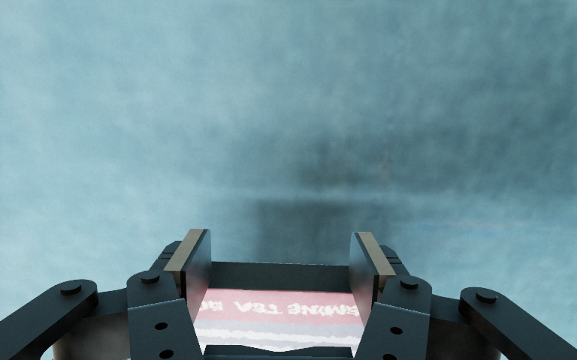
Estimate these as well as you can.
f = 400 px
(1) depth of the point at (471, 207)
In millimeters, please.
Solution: 219 mm.
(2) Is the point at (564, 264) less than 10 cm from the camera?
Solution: No.
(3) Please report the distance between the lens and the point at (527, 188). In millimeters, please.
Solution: 213 mm.
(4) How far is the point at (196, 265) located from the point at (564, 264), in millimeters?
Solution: 224 mm.
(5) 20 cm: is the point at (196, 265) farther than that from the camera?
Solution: No.
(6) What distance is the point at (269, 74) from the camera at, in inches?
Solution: 7.3 in.
